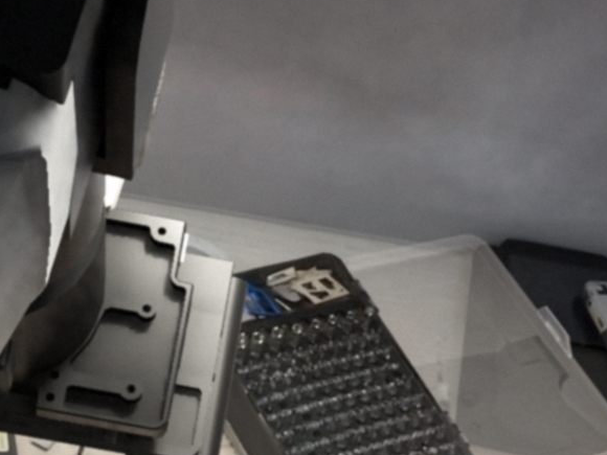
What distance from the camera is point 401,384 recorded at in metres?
0.834

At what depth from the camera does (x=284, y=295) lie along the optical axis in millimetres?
869

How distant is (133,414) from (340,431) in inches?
15.61

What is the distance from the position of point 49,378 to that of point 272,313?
44.4 cm

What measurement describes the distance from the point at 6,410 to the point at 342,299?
46.5 centimetres

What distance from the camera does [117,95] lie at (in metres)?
0.283

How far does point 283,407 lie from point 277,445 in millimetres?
29

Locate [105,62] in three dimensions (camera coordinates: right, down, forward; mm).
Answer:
(-35, -29, 283)

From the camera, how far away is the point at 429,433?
80.3 centimetres

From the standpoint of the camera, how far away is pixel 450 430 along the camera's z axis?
0.816 metres

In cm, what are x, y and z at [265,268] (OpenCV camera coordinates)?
(-2.1, 2.2, 87.4)

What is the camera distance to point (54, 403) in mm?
411

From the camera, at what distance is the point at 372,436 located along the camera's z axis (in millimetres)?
802

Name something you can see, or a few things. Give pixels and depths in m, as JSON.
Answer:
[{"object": "screwdriver bit case", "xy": [411, 377], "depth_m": 0.825}]

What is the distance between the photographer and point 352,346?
84.3 centimetres
